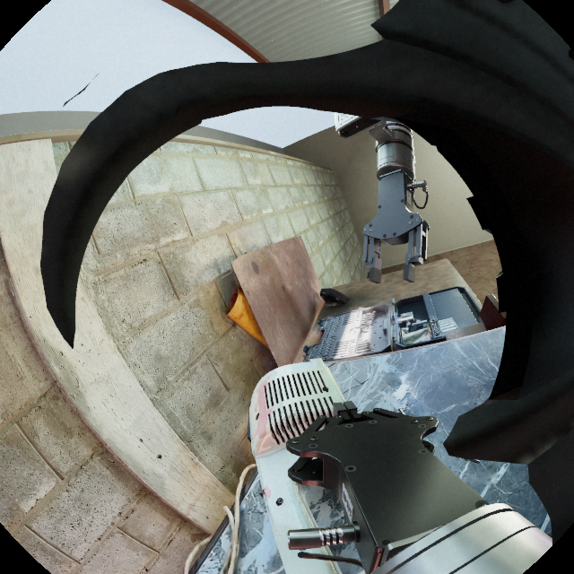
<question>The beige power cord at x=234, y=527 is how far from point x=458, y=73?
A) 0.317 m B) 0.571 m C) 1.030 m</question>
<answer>A)</answer>
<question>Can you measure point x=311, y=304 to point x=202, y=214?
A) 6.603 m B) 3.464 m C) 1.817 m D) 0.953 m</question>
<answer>D)</answer>
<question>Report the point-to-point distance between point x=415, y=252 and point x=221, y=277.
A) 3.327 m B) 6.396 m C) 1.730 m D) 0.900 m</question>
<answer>D)</answer>
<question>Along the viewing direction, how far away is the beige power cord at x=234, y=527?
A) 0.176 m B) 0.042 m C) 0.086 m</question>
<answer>A)</answer>
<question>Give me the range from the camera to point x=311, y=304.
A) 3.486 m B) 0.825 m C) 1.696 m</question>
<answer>C)</answer>
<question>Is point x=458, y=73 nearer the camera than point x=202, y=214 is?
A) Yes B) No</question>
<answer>A)</answer>
